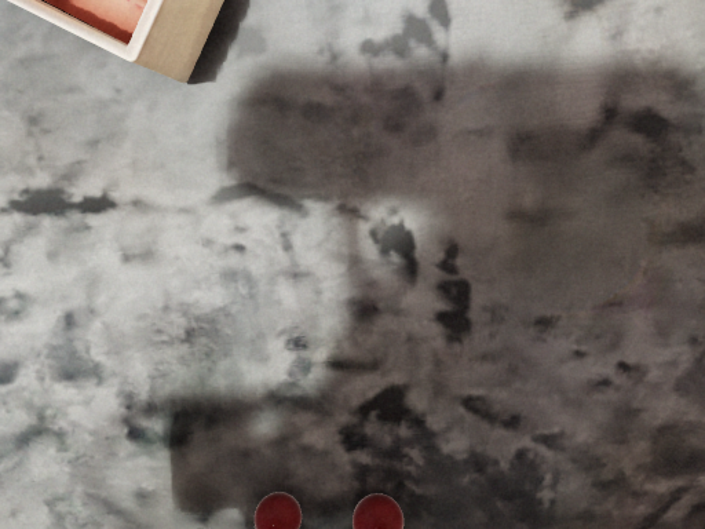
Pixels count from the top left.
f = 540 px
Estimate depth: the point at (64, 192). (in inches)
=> About 6.1 in.
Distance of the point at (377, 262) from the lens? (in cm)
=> The point at (377, 262) sits about 16.0 cm away.
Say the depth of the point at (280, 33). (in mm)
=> 148 mm from the camera.
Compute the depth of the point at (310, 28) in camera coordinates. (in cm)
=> It's roughly 14.8 cm from the lens.
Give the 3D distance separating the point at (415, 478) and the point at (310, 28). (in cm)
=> Just about 13.9 cm.
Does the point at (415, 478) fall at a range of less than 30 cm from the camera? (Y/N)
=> Y
